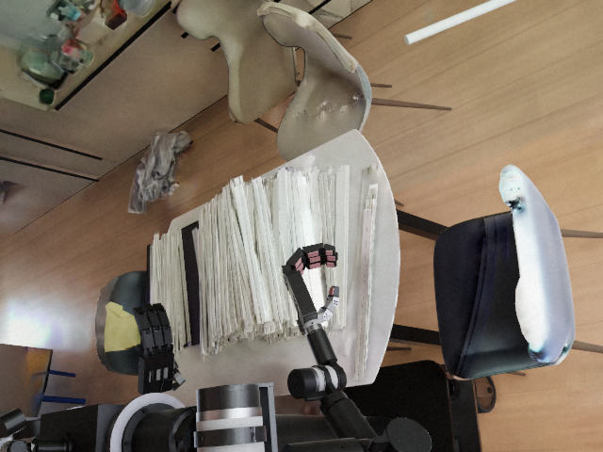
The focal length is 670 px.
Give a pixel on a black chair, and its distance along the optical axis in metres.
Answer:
(499, 262), 1.990 metres

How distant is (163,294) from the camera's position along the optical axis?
2.761 meters

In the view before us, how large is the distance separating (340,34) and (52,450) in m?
2.477

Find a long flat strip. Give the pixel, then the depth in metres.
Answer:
(366, 257), 1.976 metres

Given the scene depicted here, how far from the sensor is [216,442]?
1214 millimetres

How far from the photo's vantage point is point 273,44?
309.4cm

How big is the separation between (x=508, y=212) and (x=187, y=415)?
1.140 meters

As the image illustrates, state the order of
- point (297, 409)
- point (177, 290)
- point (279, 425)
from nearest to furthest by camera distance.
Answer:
point (279, 425) < point (297, 409) < point (177, 290)

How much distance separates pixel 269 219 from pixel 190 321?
63.9 cm

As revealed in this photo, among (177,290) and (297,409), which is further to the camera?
(177,290)

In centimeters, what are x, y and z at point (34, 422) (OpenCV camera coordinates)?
(-74.0, 54.4, 185.7)

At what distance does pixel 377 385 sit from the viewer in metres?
2.304

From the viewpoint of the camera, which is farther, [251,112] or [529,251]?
[251,112]

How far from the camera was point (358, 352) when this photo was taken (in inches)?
75.77

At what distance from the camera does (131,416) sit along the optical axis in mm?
1432

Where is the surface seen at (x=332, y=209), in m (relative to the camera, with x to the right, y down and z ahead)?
(0.097, -0.052, 2.133)

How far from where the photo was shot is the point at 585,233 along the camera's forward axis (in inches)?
80.23

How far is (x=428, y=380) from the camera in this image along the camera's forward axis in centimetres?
215.5

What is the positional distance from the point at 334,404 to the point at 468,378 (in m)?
0.621
